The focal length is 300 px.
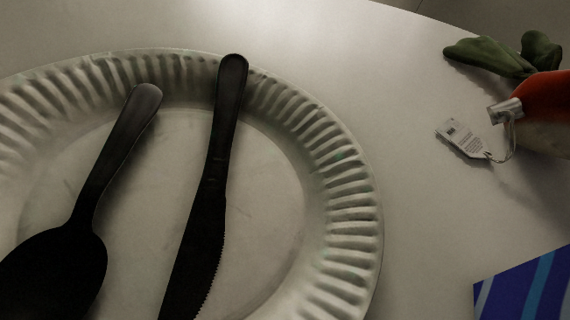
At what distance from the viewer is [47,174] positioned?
0.532 feet

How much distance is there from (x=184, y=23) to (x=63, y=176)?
168mm

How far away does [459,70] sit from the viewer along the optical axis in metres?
0.314

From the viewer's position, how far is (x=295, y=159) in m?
0.197

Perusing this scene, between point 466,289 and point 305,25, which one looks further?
point 305,25

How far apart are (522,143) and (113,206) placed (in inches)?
11.99

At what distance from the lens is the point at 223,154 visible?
17.8cm

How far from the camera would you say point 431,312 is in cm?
15.5

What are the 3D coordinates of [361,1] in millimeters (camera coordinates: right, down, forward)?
(94, -195, 367)

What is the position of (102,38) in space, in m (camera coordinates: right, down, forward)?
(-0.137, -0.091, 0.236)

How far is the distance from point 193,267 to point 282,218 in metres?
0.052

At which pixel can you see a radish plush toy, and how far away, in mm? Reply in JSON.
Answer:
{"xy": [539, 121], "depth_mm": 221}

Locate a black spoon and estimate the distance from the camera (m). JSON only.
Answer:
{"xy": [60, 271], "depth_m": 0.135}

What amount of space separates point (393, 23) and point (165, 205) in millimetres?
325

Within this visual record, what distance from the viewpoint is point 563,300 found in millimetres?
113

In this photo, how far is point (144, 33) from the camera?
249 mm

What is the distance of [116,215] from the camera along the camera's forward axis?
15.5 cm

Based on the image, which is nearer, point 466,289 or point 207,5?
point 466,289

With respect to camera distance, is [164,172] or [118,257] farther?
[164,172]

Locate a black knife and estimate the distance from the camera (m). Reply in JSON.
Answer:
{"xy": [228, 97], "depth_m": 0.202}
